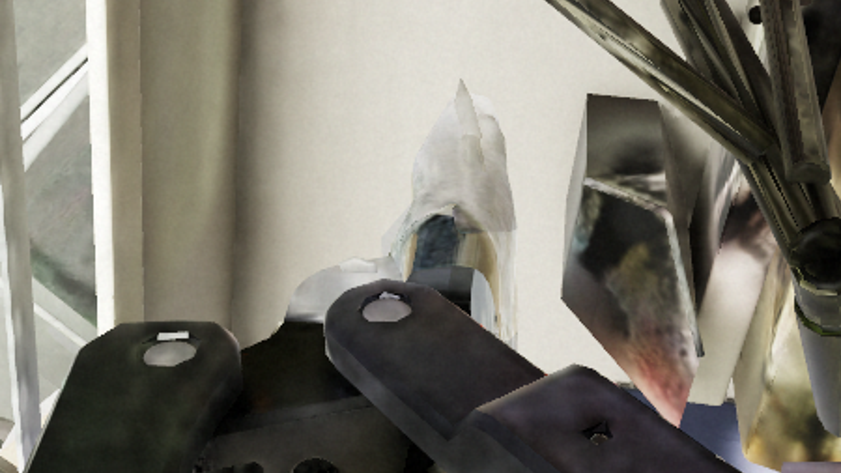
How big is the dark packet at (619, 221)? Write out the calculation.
Physical size ≈ 12.4 cm
Opposite edges: (604, 95), (640, 390)
Apparent size = √((640 - 604)² + (390 - 95)²) = 297 px
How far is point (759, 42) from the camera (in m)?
0.463
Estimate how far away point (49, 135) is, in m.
1.049
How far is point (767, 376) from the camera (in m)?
0.481
